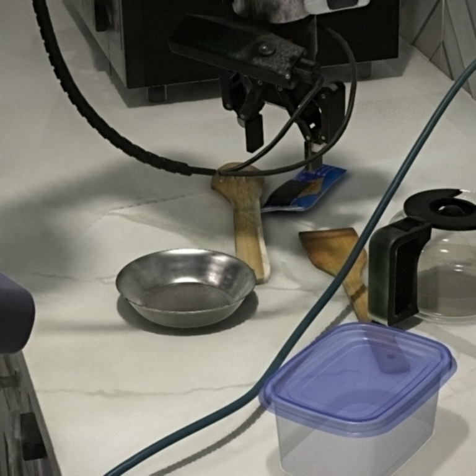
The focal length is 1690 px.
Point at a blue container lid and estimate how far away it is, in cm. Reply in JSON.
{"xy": [377, 383], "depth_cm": 133.8}
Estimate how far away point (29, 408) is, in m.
1.654
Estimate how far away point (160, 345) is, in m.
1.541
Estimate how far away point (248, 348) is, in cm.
153.4
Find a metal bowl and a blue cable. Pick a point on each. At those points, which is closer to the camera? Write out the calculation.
Metal bowl: at (190, 280), depth ~ 165.2 cm
Blue cable: at (289, 343), depth ~ 147.6 cm
Depths: 147.6 < 165.2
Closer: blue cable
